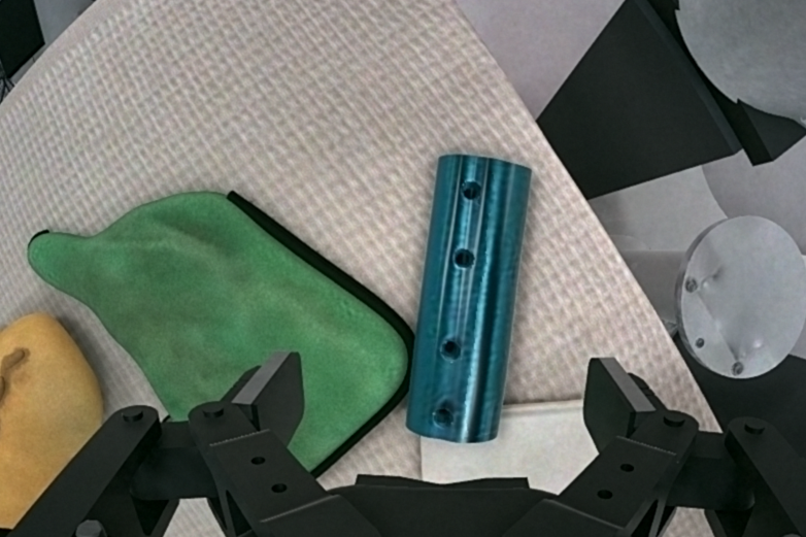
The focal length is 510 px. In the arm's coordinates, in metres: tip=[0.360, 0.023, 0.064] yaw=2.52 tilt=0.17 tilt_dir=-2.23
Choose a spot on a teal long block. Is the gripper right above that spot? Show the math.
Teal long block: pixel (466, 248)
Where the gripper would land: (443, 315)
Gap right in the image ≈ 0.013 m
Gap up in the image ≈ 0.039 m
Image right, in the arm's axes = (cos(yaw), sin(yaw)) = (cos(2.52), sin(2.52)) = (-0.813, 0.582)
Image up, in the arm's axes = (-sin(yaw), cos(yaw)) = (-0.582, -0.813)
Move = gap right × image right + gap up × image up = 0.013 × (-0.813, 0.582) + 0.039 × (-0.582, -0.813) = (-0.033, -0.024) m
New position = tip + move = (0.360, 0.023) + (-0.033, -0.024) = (0.327, -0.001) m
Distance to move = √((-0.033)² + (-0.024)²) = 0.041 m
Lined up (within 0.02 m)? 0.041 ≥ 0.02, so no
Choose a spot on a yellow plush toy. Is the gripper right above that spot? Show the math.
Yellow plush toy: pixel (30, 422)
Where the gripper would land: (443, 315)
Gap right in the image ≈ -0.279 m
Gap up in the image ≈ -0.082 m
Image right, in the arm's axes = (cos(yaw), sin(yaw)) = (cos(2.52), sin(2.52)) = (-0.813, 0.582)
Image up, in the arm's axes = (-sin(yaw), cos(yaw)) = (-0.582, -0.813)
Move = gap right × image right + gap up × image up = -0.279 × (-0.813, 0.582) + (-0.082) × (-0.582, -0.813) = (0.275, -0.096) m
New position = tip + move = (0.360, 0.023) + (0.275, -0.096) = (0.635, -0.073) m
Distance to move = √(0.275² + (-0.096)²) = 0.291 m
Lined up (within 0.02 m)? 0.291 ≥ 0.02, so no
